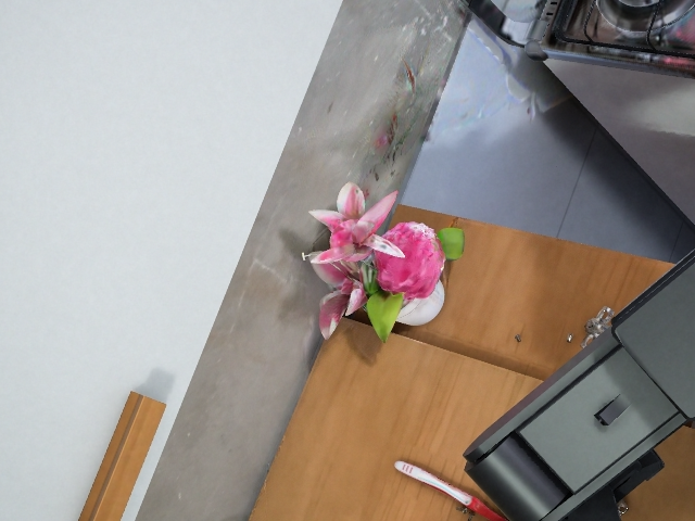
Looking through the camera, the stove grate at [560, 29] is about 1.59 m away.
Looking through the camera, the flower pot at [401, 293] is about 1.40 m away.
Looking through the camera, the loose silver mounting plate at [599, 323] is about 1.37 m away.
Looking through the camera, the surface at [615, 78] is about 1.59 m away.
